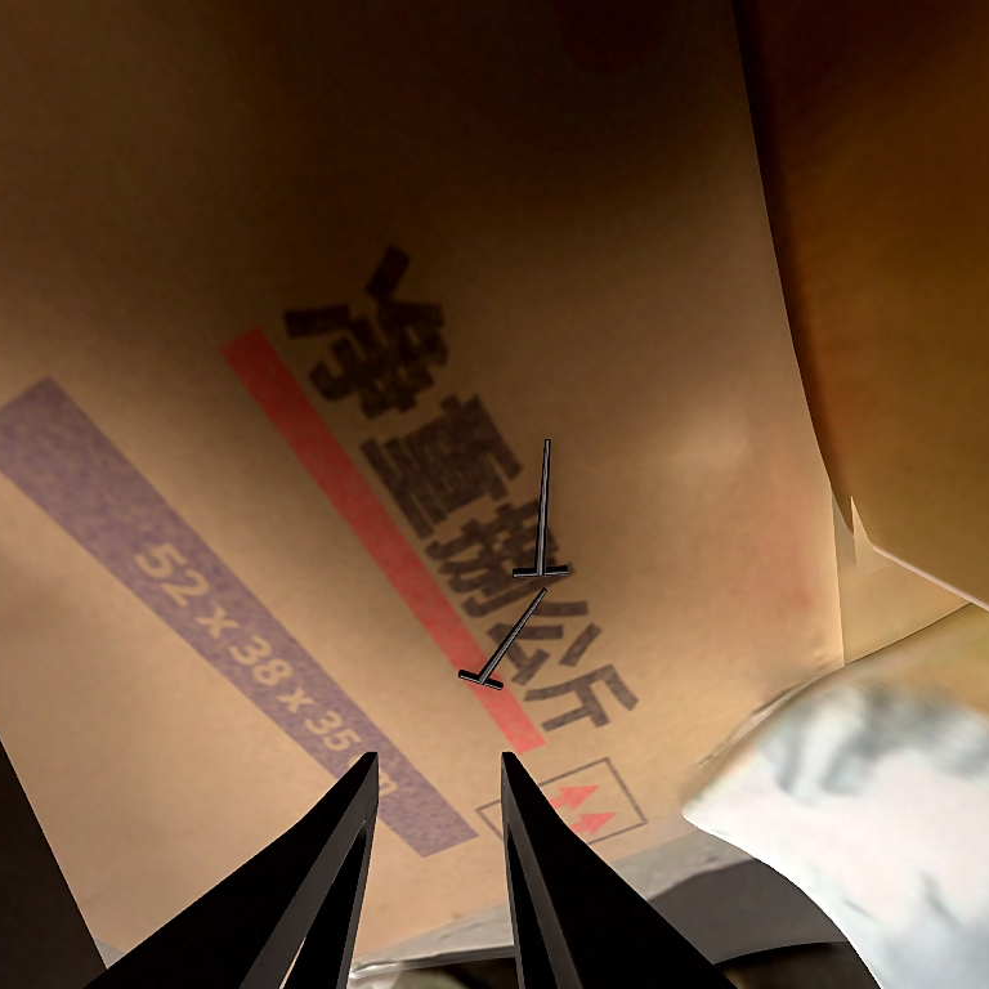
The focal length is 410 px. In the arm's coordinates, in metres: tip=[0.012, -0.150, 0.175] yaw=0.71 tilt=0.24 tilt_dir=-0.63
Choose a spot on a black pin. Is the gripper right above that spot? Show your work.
Black pin: pixel (523, 572)
Where the gripper would land: (438, 555)
Error right in the image ≈ 0.044 m
Error up in the image ≈ -0.007 m
Image right, in the arm's axes = (cos(yaw), sin(yaw)) = (cos(0.71), sin(0.71)) = (0.758, 0.652)
Image up, in the arm's axes = (-sin(yaw), cos(yaw)) = (-0.652, 0.758)
Move = error right * image right + error up * image up = 0.044 * (0.758, 0.652) + (-0.007) * (-0.652, 0.758) = (0.038, 0.023) m
Goal = tip + move = (0.012, -0.150) + (0.038, 0.023) = (0.050, -0.127) m
Length of the move = sqrt(0.038^2 + 0.023^2) = 0.044 m
Lined up (within 0.02 m)? 0.044 >= 0.02, so no
